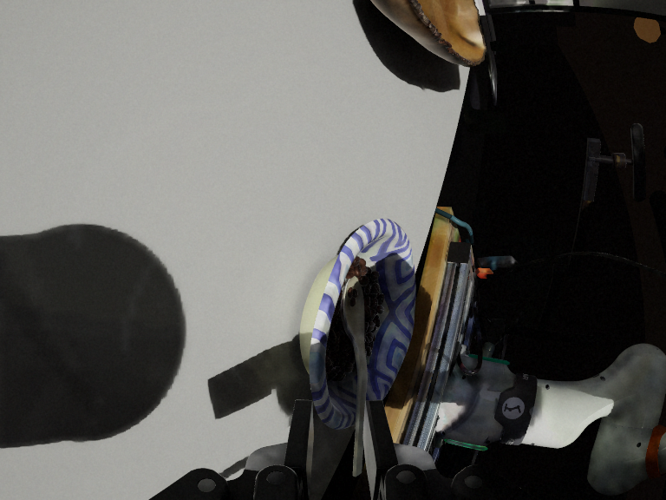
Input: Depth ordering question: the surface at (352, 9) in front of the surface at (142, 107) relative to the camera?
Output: no
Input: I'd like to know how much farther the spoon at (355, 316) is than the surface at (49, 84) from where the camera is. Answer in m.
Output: 0.172 meters
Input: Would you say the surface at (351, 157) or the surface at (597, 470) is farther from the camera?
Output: the surface at (597, 470)
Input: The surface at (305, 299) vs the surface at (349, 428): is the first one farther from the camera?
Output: no
